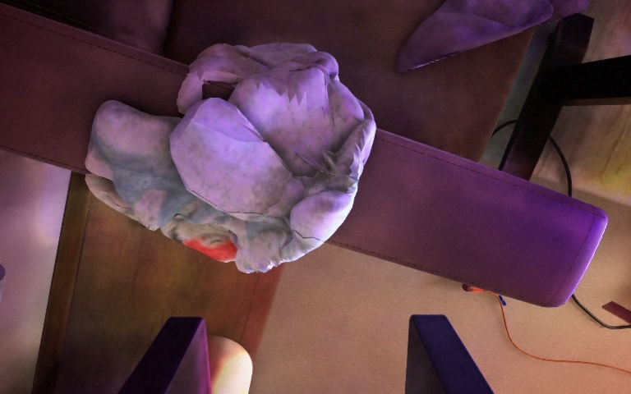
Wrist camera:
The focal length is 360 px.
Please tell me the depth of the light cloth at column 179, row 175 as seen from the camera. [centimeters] The camera is 26.4 centimeters from the light cloth at column 179, row 175.
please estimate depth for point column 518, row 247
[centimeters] It's about 30.2 centimeters away.
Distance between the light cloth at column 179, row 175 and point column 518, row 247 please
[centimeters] About 28.0 centimeters apart.
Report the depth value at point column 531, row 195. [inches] Its depth is about 11.5 inches.
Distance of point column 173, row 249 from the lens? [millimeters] Close to 1019 millimeters.
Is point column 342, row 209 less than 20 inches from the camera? Yep.
